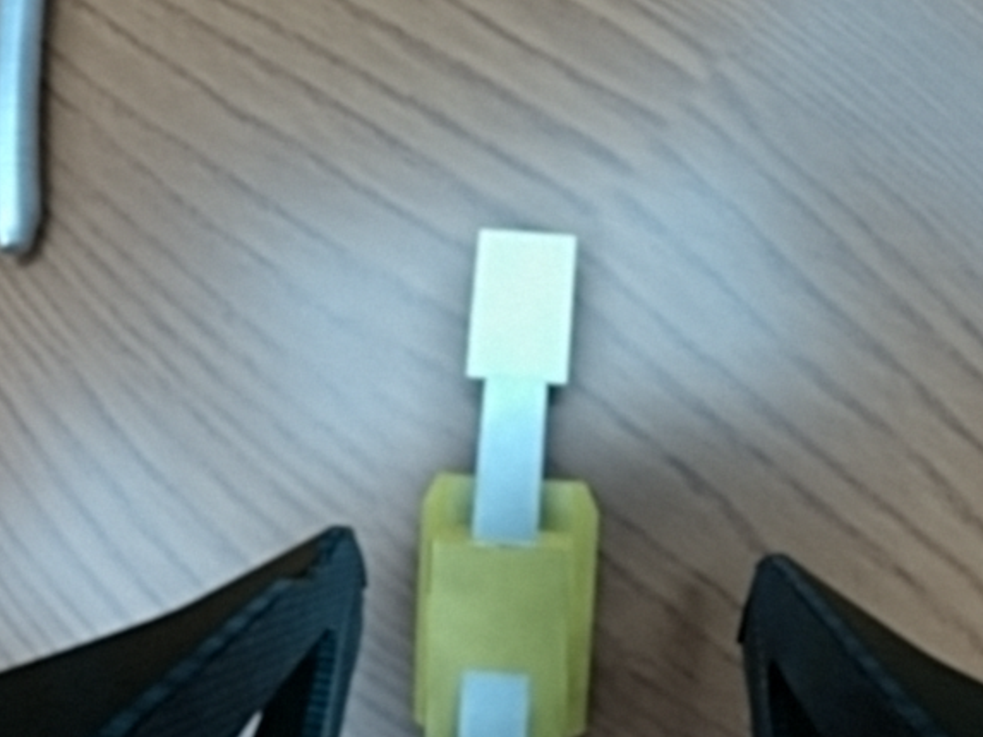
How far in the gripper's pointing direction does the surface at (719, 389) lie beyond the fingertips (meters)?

0.037

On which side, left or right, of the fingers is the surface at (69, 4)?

left

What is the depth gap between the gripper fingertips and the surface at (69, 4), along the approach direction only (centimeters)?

7.3

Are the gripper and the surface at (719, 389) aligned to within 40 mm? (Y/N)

Y

